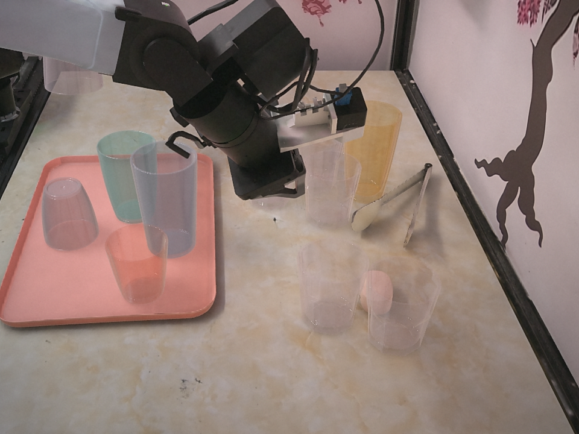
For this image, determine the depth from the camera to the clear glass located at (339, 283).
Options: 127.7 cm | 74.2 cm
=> 74.2 cm
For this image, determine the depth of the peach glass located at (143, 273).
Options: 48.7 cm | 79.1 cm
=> 79.1 cm
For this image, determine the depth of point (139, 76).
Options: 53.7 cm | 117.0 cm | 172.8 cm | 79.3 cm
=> 53.7 cm
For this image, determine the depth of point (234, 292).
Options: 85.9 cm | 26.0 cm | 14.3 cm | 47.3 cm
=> 85.9 cm
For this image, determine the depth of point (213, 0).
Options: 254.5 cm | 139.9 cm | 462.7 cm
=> 139.9 cm
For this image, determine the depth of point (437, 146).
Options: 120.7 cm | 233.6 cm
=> 120.7 cm
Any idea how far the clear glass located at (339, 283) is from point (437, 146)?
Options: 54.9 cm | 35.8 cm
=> 54.9 cm
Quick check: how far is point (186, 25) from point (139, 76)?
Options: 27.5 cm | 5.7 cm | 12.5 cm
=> 5.7 cm
